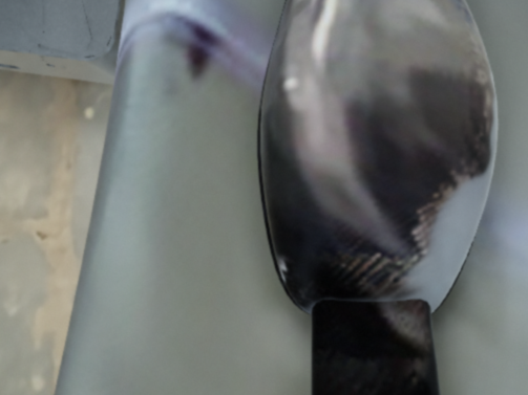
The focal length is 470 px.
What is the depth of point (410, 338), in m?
0.106
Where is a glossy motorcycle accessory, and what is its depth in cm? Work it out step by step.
Pixel: (395, 159)
Edge pixels: (260, 193), (487, 193)
Size in the image = 487 − 260 = 227 px
Actual size ≈ 5.1 cm
Depth = focal length × actual size / size in the image = 470 × 5.1 / 227 = 10.6 cm
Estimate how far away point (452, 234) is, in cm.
10.5
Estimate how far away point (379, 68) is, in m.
0.096
